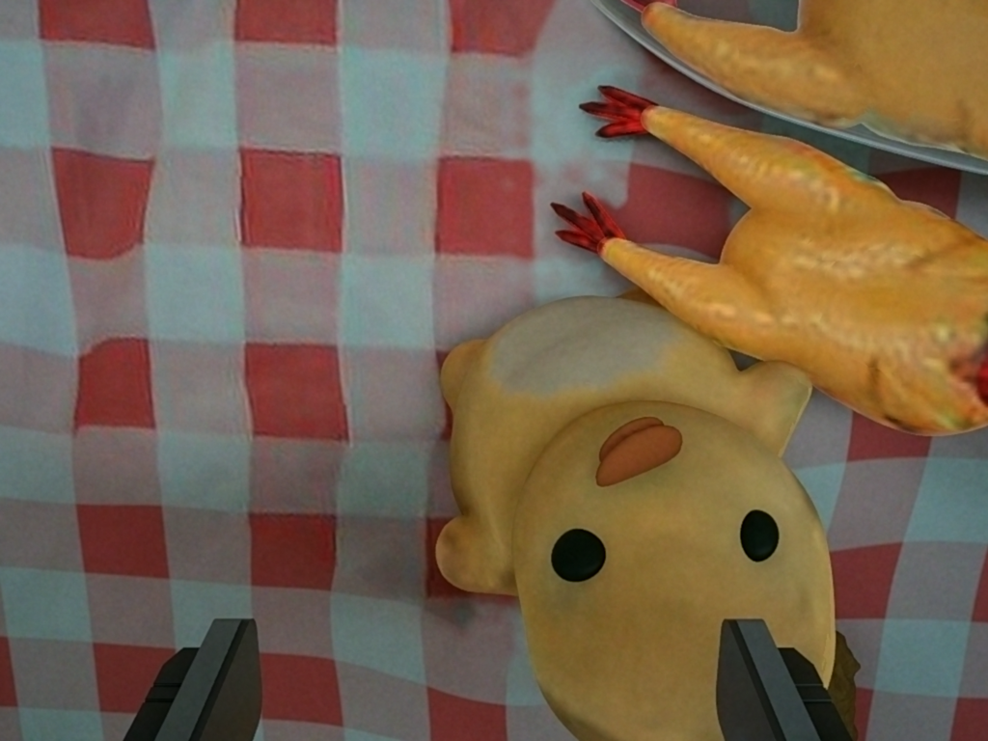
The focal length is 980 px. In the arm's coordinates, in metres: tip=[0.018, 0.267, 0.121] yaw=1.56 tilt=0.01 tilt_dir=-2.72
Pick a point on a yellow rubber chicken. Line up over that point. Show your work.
Yellow rubber chicken: pixel (908, 353)
Spot straight below the gripper: (494, 368)
Gap right in the picture: about 0.131 m
Gap up in the picture: about 0.018 m
Picture right, in the arm's axes = (cos(yaw), sin(yaw)) = (cos(1.56), sin(1.56)) = (0.011, 1.000)
Picture up, in the arm's axes = (-sin(yaw), cos(yaw)) = (-1.000, 0.011)
Move = gap right * picture right + gap up * picture up = 0.131 * (0.011, 1.000) + 0.018 * (-1.000, 0.011) = (-0.017, 0.131) m
Target = tip + move = (0.018, 0.267) + (-0.017, 0.131) = (0.001, 0.398) m
Length of the move = sqrt((-0.017)^2 + 0.131^2) = 0.132 m
Lined up to begin with (within 0.02 m)? 0.132 >= 0.02, so no
